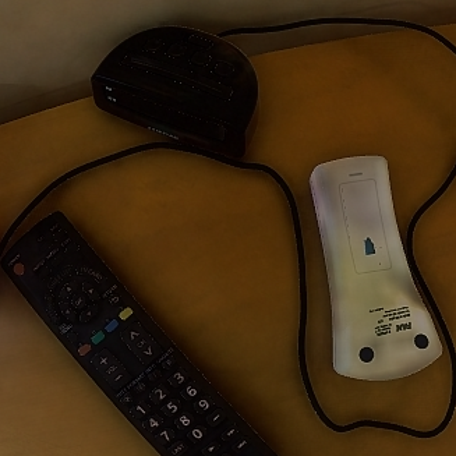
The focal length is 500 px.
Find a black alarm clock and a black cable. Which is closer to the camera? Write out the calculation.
Black alarm clock: at (163, 95), depth ≈ 27.2 cm
Black cable: at (53, 186), depth ≈ 30.1 cm
Depths: 27.2 < 30.1
Closer: black alarm clock
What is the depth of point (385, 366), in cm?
25.6
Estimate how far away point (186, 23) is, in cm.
29.6
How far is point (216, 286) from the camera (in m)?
0.303
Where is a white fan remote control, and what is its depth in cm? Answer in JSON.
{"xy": [406, 338], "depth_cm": 25.9}
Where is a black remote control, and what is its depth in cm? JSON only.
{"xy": [69, 271], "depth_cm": 28.2}
